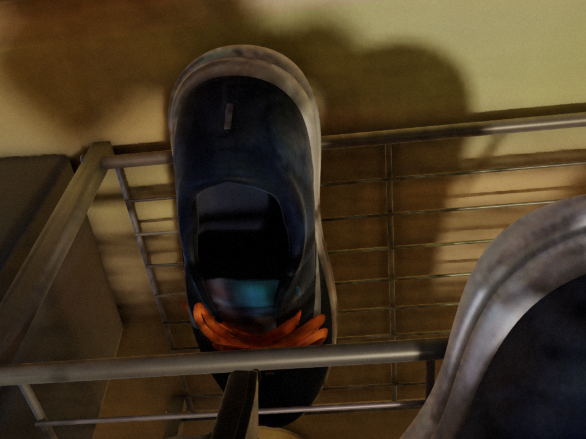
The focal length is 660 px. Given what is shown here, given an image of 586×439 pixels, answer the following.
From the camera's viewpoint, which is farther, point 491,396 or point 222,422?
point 491,396

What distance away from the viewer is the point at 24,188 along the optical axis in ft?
1.475

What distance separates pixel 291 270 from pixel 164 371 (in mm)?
109

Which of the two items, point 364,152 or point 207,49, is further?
point 364,152

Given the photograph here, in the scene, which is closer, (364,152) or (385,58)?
(385,58)

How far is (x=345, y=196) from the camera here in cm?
51.0

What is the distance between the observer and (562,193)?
503 millimetres

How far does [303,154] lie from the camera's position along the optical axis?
375 millimetres

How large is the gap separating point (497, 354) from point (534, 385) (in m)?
0.023

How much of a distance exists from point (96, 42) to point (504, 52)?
27.5 centimetres

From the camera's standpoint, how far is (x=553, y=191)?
0.503 m

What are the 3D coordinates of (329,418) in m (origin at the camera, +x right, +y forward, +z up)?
(0.036, 0.662, -0.201)

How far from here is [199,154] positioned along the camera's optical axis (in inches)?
13.39

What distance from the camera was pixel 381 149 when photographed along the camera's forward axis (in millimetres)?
486

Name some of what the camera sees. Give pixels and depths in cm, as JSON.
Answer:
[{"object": "navy sneaker", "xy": [247, 276], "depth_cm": 48.7}]

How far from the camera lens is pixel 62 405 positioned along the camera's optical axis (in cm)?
44.8

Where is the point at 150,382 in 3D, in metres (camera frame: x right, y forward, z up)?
(-0.139, 0.638, -0.158)

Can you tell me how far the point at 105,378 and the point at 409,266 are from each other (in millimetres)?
310
